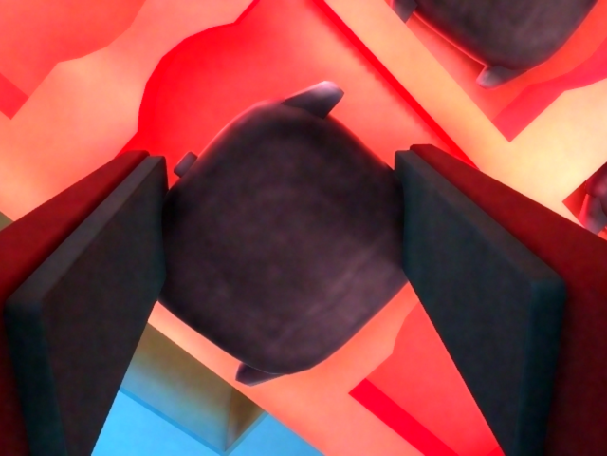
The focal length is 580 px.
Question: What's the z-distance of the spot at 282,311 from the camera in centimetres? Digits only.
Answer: 10.3

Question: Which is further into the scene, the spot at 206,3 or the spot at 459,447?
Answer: spot at 459,447

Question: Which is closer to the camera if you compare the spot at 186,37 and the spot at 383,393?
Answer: spot at 186,37

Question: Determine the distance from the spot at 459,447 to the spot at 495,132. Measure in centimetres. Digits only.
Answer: 10.0

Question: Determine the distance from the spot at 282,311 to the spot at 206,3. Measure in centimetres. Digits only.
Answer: 6.0

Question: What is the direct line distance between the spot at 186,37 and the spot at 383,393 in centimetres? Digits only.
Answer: 10.8

